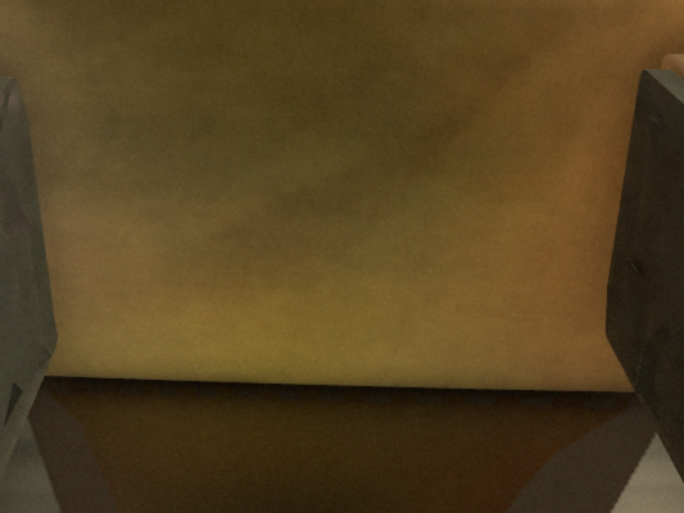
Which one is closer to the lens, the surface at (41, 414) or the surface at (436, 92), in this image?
Looking at the surface at (41, 414) and the surface at (436, 92), what sits nearer the lens is the surface at (436, 92).

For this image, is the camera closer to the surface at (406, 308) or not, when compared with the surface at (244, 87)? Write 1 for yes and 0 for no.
0

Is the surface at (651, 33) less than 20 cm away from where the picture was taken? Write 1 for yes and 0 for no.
1

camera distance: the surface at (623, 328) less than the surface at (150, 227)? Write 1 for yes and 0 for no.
1

